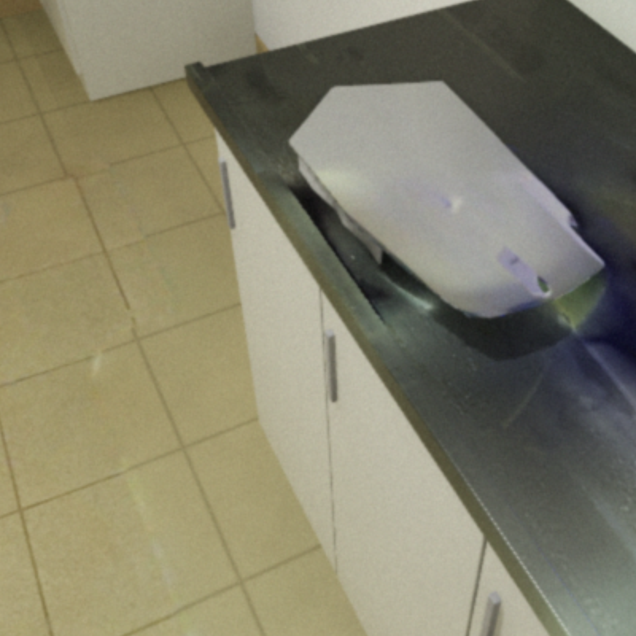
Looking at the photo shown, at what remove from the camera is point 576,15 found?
1.277 meters

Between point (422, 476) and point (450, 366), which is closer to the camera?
point (450, 366)

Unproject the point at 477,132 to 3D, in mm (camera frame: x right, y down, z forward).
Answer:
(195, -226, 1070)

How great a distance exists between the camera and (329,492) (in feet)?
4.580

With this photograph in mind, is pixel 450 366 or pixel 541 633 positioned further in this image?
pixel 450 366

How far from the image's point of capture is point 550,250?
88.6 centimetres

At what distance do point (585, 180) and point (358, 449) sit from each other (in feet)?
1.424

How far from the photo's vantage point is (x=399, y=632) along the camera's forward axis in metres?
1.273

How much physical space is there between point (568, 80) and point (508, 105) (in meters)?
0.106

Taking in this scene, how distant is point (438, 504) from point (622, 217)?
38.1 centimetres

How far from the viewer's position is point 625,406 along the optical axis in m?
0.808

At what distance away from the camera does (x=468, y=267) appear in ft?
2.732

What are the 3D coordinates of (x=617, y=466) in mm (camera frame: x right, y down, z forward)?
(262, 129, 766)

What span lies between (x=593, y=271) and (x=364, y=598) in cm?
75.0

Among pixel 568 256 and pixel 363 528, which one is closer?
pixel 568 256

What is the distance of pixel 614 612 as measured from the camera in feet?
2.231

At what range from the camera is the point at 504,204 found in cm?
92.9
